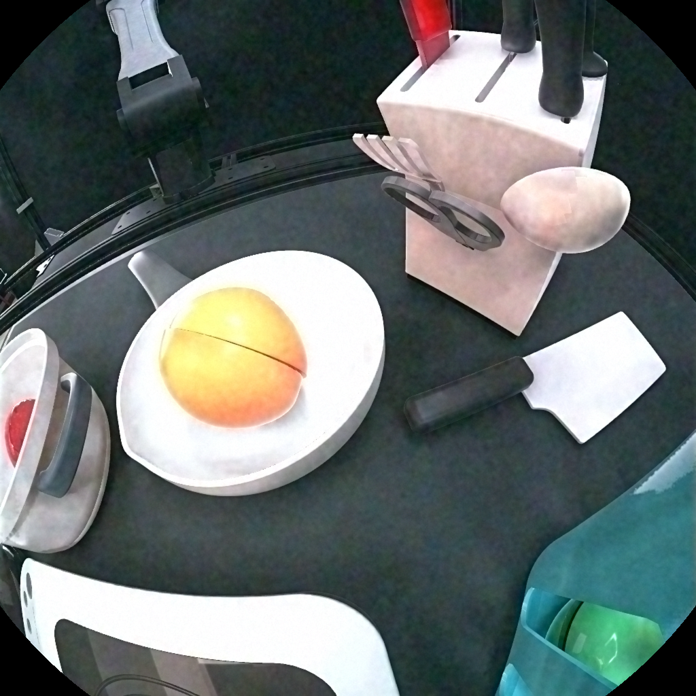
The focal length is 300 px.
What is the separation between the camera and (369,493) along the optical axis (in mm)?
102

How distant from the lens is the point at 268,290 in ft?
0.511

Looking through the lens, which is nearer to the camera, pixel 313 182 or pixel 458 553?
pixel 458 553

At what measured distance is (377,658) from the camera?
1.70 inches

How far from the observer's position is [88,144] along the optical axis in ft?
0.819

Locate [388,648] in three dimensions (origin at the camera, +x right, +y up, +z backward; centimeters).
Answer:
(1.4, -10.4, -6.5)

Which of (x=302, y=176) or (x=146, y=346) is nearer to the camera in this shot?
(x=146, y=346)

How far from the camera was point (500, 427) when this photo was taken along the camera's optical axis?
112 mm

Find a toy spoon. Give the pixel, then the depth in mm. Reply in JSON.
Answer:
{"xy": [572, 214], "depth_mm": 52}

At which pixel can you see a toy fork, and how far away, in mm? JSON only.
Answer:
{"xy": [383, 154], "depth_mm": 82}

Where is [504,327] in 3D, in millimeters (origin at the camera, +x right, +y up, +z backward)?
(77, 10, -133)

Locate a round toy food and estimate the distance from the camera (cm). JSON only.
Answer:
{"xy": [225, 356], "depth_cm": 8.0}

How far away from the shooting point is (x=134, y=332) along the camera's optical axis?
168 millimetres

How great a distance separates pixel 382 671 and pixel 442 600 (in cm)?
4.3

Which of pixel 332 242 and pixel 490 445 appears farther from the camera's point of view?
pixel 332 242

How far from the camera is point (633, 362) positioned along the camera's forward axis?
0.114 meters

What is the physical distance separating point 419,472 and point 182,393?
0.088m

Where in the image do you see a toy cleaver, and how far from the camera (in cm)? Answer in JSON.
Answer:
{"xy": [580, 363], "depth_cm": 11.8}

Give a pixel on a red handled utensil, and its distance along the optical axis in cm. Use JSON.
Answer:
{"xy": [433, 41], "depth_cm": 6.3}

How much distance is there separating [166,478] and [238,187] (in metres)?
0.270

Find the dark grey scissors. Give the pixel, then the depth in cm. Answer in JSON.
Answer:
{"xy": [496, 239], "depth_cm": 7.5}

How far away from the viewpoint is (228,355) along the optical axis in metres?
0.080

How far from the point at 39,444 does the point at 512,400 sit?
195 millimetres
